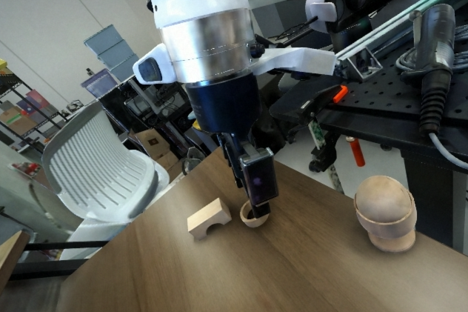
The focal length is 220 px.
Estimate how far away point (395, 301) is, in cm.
18.7
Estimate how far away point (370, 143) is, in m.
1.250
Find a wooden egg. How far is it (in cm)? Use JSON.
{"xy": [377, 193], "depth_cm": 18.1}
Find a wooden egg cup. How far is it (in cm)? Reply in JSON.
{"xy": [393, 242], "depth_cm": 21.2}
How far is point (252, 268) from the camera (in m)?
0.271
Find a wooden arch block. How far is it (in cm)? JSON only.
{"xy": [221, 211], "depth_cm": 33.2}
